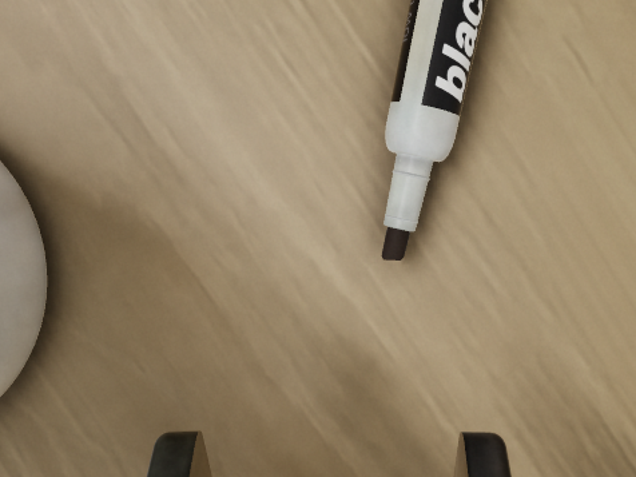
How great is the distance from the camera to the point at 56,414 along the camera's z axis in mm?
189

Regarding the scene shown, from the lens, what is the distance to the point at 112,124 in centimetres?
18.3

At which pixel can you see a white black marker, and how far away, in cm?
(457,27), 15.9 cm

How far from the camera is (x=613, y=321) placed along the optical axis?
0.18m

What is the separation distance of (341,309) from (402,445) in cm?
4.0

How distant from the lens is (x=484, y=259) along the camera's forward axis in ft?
0.59

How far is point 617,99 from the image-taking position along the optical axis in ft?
0.57

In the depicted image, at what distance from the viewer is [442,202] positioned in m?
0.18

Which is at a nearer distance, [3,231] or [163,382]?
[3,231]

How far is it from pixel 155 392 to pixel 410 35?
0.11m

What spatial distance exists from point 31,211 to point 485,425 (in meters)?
0.13

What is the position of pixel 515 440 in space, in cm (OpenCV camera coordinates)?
(5.2, 5.4, 18.1)

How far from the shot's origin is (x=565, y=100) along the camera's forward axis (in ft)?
0.57

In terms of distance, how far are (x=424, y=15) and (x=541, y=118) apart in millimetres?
42

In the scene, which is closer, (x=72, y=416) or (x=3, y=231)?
(x=3, y=231)

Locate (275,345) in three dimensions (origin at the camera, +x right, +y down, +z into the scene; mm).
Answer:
(-11, 28, 184)

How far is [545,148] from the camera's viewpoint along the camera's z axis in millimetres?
176
